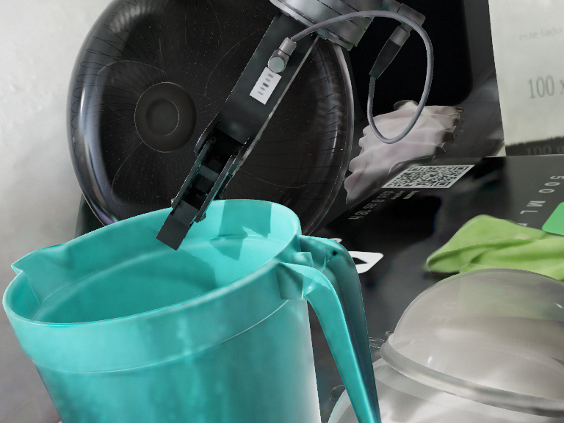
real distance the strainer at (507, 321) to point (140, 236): 223 millimetres.
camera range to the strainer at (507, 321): 385 millimetres.
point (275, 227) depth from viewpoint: 393 millimetres.
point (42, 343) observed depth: 296 millimetres.
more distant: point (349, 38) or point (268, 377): Point (349, 38).
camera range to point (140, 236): 424 millimetres.
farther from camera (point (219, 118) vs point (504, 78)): Point (504, 78).
